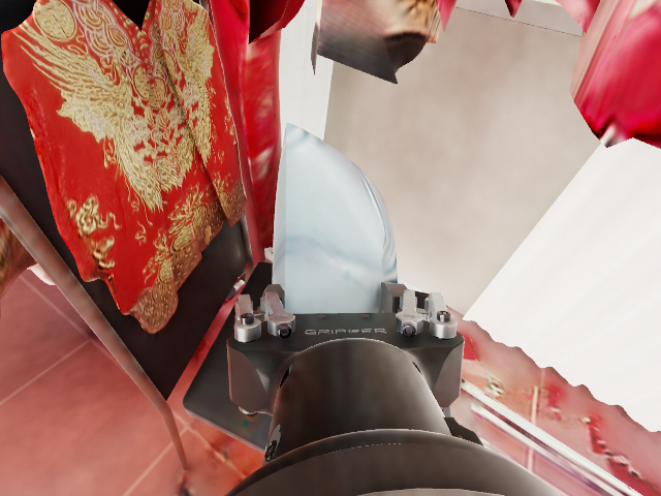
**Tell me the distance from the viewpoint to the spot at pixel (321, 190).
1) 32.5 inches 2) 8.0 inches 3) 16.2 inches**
2)

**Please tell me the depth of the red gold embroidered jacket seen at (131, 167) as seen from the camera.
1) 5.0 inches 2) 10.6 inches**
2)

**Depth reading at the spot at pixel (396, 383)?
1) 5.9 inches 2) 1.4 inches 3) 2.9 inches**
3)

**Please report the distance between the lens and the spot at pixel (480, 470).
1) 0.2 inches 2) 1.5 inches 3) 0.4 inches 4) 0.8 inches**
2)

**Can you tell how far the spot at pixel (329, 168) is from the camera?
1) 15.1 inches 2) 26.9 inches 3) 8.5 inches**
3)

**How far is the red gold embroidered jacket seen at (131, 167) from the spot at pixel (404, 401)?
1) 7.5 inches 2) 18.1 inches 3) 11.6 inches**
3)

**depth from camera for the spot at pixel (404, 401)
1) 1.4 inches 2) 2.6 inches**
2)

